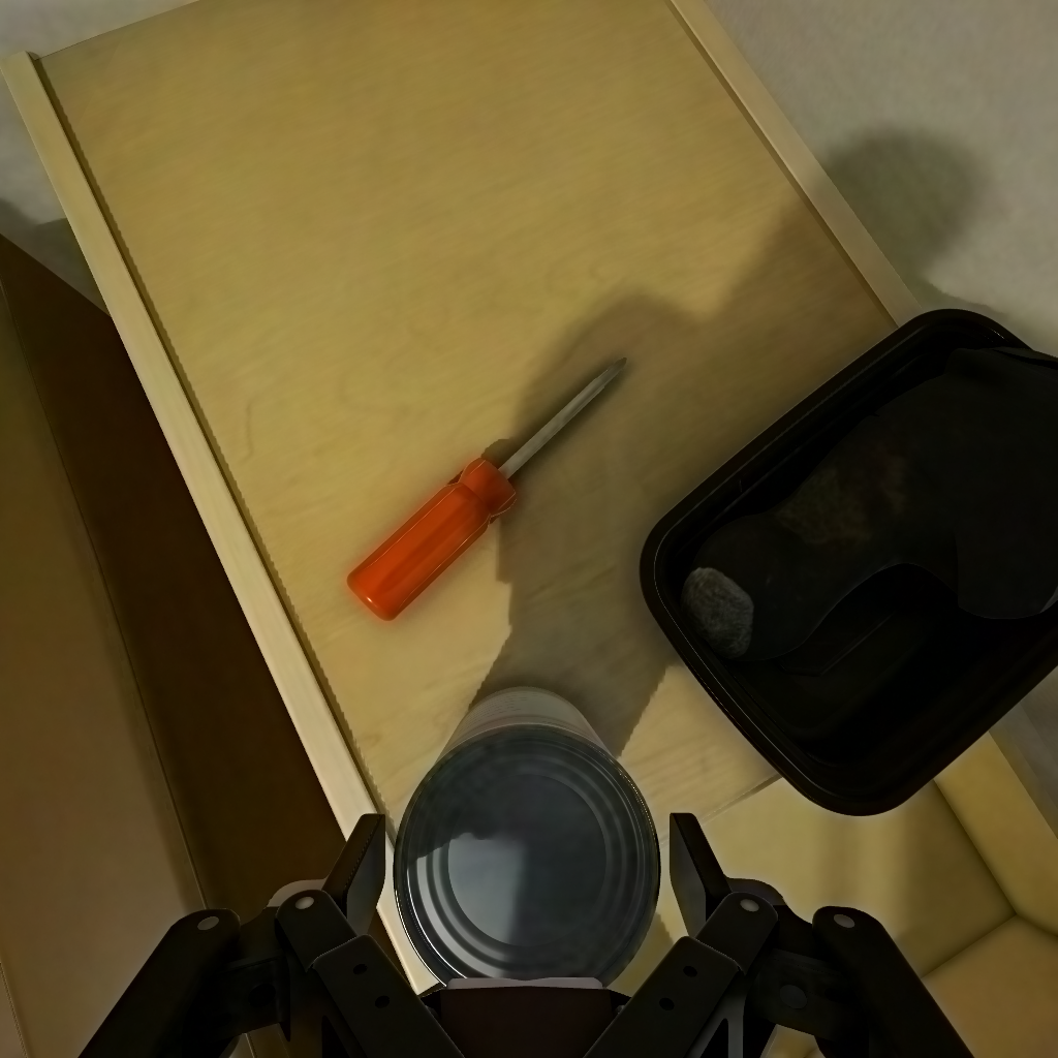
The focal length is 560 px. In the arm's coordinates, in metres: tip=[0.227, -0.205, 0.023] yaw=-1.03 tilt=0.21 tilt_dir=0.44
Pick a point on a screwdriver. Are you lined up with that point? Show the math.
Screwdriver: pixel (462, 526)
Spot straight below the gripper: (525, 765)
Error right in the picture: about -0.030 m
Error up in the picture: about 0.109 m
Picture right, in the arm's axes = (cos(yaw), sin(yaw)) = (cos(-1.03), sin(-1.03)) = (0.515, -0.857)
Picture up, in the arm's axes = (-sin(yaw), cos(yaw)) = (0.857, 0.515)
Move = error right * picture right + error up * picture up = -0.030 * (0.515, -0.857) + 0.109 * (0.857, 0.515) = (0.078, 0.082) m
New position = tip + move = (0.227, -0.205) + (0.078, 0.082) = (0.305, -0.123) m
Distance to move = sqrt(0.078^2 + 0.082^2) = 0.113 m
Lined up (within 0.02 m)? 0.113 >= 0.02, so no
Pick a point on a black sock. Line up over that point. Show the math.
Black sock: pixel (891, 493)
Spot straight below the gripper: (525, 765)
Error right in the picture: about 0.148 m
Error up in the picture: about 0.118 m
Picture right, in the arm's axes = (cos(yaw), sin(yaw)) = (cos(-1.03), sin(-1.03)) = (0.515, -0.857)
Picture up, in the arm's axes = (-sin(yaw), cos(yaw)) = (0.857, 0.515)
Move = error right * picture right + error up * picture up = 0.148 * (0.515, -0.857) + 0.118 * (0.857, 0.515) = (0.177, -0.066) m
New position = tip + move = (0.227, -0.205) + (0.177, -0.066) = (0.404, -0.271) m
Distance to move = sqrt(0.177^2 + (-0.066)^2) = 0.189 m
Already lined up (within 0.02 m)? 0.189 >= 0.02, so no
